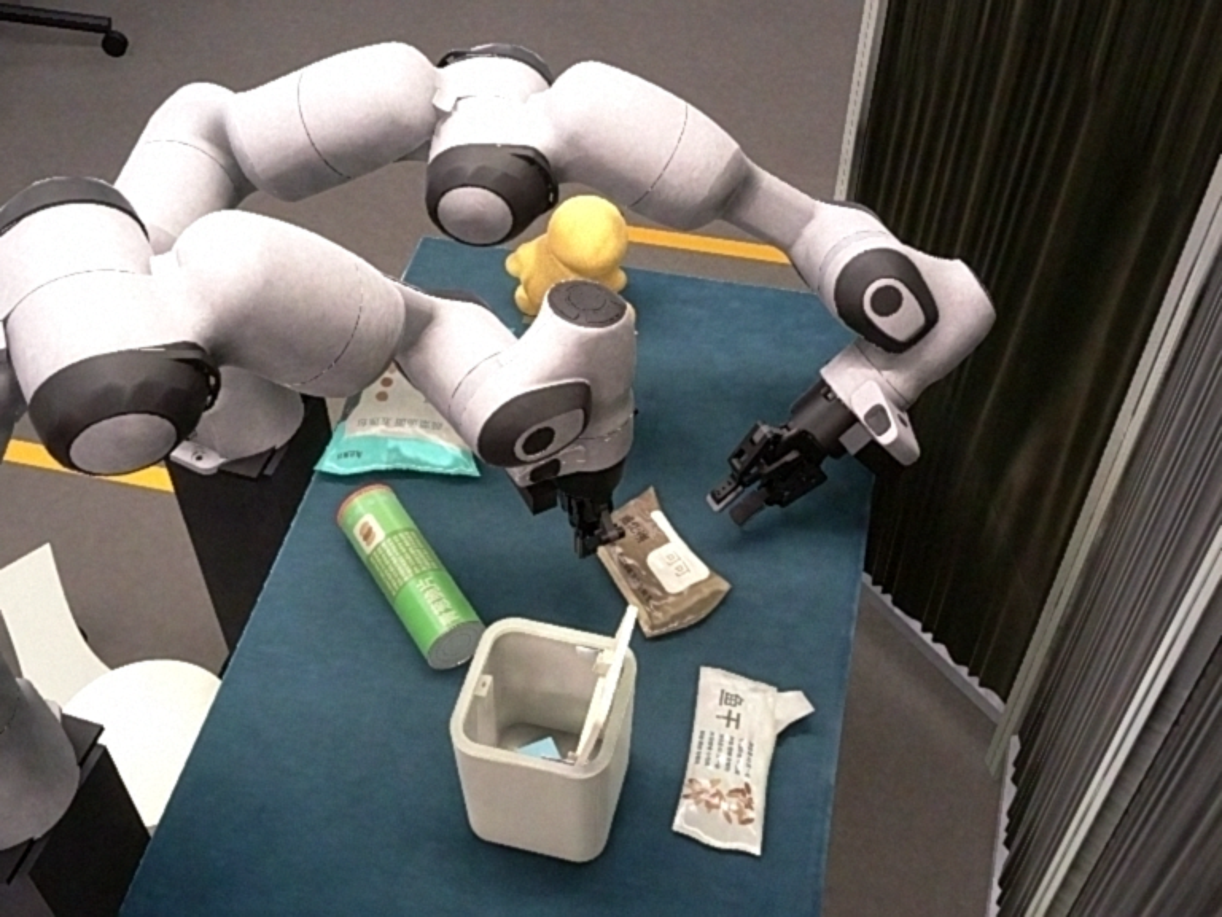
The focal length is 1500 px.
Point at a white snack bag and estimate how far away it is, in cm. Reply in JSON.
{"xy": [745, 721], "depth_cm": 144.9}
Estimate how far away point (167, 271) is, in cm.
100.6
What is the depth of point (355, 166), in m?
1.38
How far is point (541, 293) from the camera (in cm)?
177.9
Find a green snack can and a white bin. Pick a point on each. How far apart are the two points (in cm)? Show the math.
Green snack can: pixel (382, 530), depth ≈ 154.6 cm
White bin: pixel (497, 696), depth ≈ 141.8 cm
Gap in the image plane ≈ 19.7 cm
Depth gap = 154.6 - 141.8 = 12.8 cm
Distance = √(gap in the image plane² + depth gap²) = √(19.7² + 12.8²) = 23.5 cm
